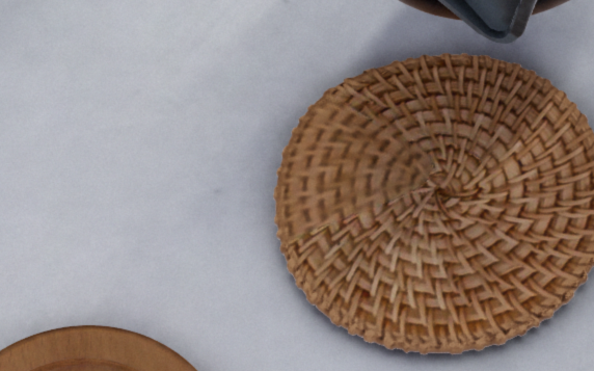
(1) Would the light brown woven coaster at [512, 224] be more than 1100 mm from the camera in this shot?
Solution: Nope
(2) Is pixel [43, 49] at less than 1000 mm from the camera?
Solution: Yep
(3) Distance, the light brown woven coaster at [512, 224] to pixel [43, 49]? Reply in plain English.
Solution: The real-world distance between the light brown woven coaster at [512, 224] and pixel [43, 49] is approximately 166 mm.
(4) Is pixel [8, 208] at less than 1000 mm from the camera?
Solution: Yep
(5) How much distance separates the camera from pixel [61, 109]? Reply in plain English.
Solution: The distance from the camera to pixel [61, 109] is 656 mm.
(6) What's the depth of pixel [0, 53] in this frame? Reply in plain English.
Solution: Looking through the camera, pixel [0, 53] is about 668 mm away.
